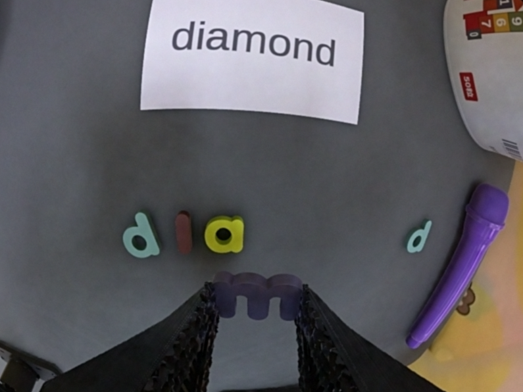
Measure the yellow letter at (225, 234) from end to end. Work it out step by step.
True span ≈ 2.4 cm
Edge pixels: (205, 234), (243, 234)
Apparent span = 243 - 205 = 38 px
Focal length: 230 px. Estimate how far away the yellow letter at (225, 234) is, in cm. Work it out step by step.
Distance = focal length × true span / apparent span = 230 × 2.4 / 38 = 14.5 cm
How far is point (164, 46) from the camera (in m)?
0.100
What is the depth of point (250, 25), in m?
0.103
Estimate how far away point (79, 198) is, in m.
0.128
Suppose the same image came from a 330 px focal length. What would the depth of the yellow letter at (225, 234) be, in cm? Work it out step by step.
Distance = focal length × true span / apparent span = 330 × 2.4 / 38 = 20.8 cm
